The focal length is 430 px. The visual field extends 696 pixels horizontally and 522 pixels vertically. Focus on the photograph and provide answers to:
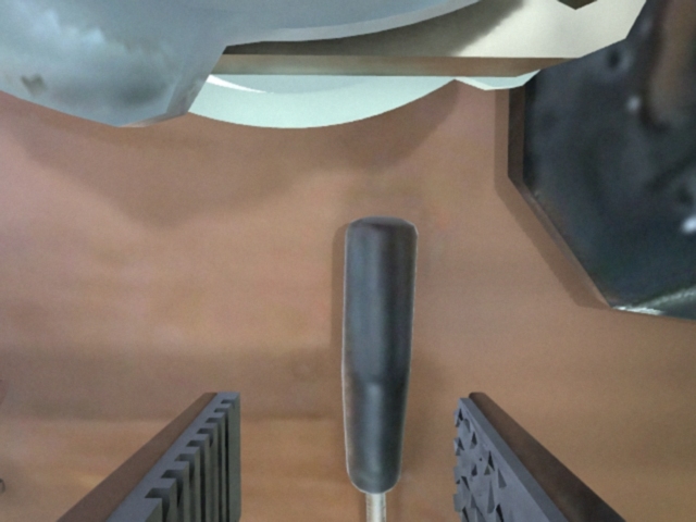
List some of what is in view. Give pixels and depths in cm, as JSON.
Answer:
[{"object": "black screwdriver", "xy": [384, 275], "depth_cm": 10.0}]

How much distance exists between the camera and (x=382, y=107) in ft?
0.237

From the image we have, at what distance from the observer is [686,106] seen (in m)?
0.095

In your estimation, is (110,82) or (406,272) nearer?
(110,82)

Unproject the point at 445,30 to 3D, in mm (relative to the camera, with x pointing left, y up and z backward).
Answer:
(-12, 28, -51)

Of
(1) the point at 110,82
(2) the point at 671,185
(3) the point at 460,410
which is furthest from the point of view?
(2) the point at 671,185

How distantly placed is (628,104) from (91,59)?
10.4cm

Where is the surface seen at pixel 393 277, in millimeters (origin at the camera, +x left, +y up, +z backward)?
(-11, -4, -100)

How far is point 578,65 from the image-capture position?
3.64 inches

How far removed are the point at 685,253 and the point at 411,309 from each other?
0.069m

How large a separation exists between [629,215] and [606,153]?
1.7 cm

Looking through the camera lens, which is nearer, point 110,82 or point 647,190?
point 110,82

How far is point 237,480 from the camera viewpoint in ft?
0.260

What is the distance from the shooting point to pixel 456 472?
0.079m

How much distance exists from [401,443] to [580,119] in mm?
94

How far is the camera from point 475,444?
2.70 inches

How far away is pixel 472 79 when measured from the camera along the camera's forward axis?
0.072 metres

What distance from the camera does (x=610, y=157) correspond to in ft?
0.323
